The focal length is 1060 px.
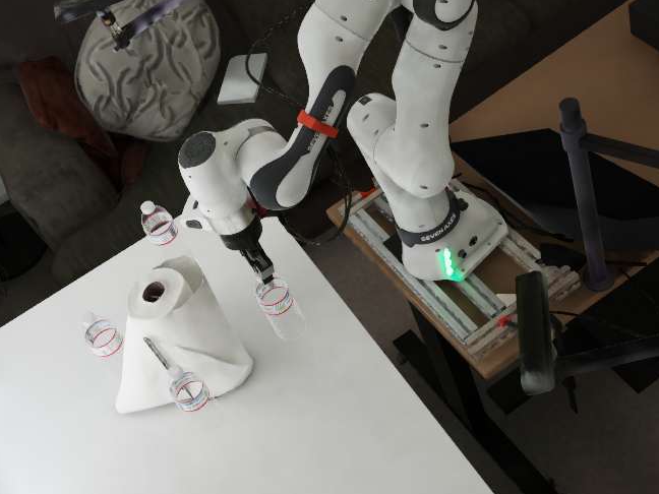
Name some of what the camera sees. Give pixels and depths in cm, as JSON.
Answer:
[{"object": "water bottle", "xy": [155, 224], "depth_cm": 221.1}]

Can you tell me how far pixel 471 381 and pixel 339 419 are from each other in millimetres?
566

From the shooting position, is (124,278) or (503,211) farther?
(124,278)

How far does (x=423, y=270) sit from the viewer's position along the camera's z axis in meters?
2.129

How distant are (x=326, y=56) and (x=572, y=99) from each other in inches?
15.77

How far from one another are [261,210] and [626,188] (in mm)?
704

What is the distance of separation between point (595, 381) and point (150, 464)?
1241 millimetres

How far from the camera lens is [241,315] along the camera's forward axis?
87.15 inches

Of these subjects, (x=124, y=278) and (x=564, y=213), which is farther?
(x=124, y=278)

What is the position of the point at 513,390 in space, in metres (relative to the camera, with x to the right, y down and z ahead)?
(0.463, 0.363, 2.678)

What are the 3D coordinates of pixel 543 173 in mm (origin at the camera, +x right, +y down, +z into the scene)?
(425, -146, 2105)

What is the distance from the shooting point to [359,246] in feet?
7.559

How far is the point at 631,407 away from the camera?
266.9cm

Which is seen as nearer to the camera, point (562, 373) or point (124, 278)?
point (562, 373)

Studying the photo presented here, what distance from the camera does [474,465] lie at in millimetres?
2686

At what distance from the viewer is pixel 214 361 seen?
2002 mm

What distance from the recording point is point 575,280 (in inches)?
80.87

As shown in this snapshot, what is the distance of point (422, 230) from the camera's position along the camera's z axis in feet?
6.675
